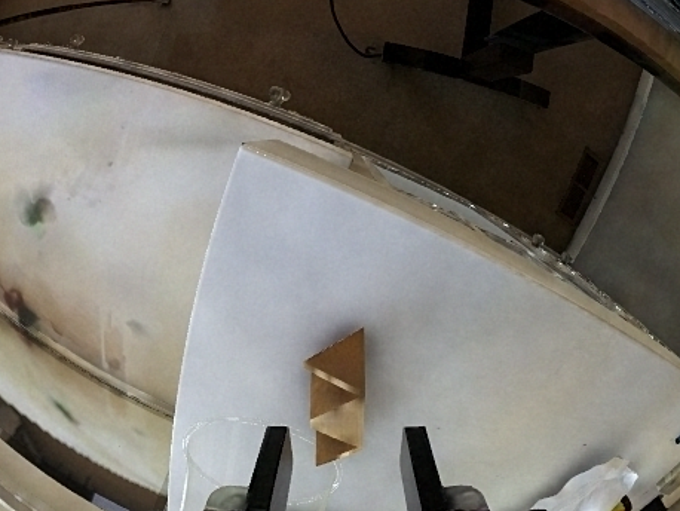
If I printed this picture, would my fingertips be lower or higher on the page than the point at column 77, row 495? higher
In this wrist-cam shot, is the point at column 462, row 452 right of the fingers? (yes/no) yes
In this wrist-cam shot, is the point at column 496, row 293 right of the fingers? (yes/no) yes
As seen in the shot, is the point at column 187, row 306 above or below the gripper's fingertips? above
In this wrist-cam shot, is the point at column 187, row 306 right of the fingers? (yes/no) no
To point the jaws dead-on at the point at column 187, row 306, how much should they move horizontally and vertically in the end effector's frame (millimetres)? 194mm left / 57mm down
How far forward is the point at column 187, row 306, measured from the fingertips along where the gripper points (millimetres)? 259mm
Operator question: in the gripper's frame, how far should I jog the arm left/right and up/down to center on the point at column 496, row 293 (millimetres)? 59mm right / 47mm up
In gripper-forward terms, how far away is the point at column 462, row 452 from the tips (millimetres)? 40mm
